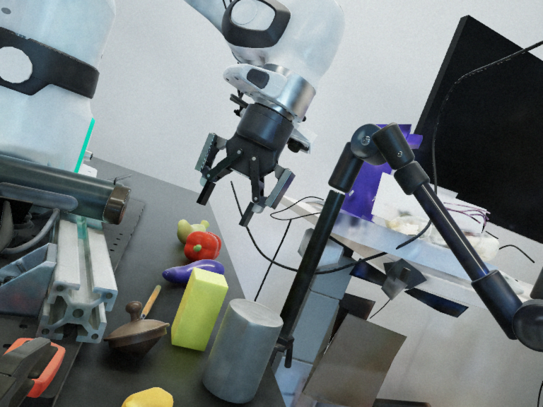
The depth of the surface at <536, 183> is 1037 mm.
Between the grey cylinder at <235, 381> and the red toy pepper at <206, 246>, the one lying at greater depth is the red toy pepper.
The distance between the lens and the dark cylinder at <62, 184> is 374 mm.
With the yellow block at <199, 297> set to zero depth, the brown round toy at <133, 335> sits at -55 mm.
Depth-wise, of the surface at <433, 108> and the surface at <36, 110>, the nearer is the surface at <36, 110>.
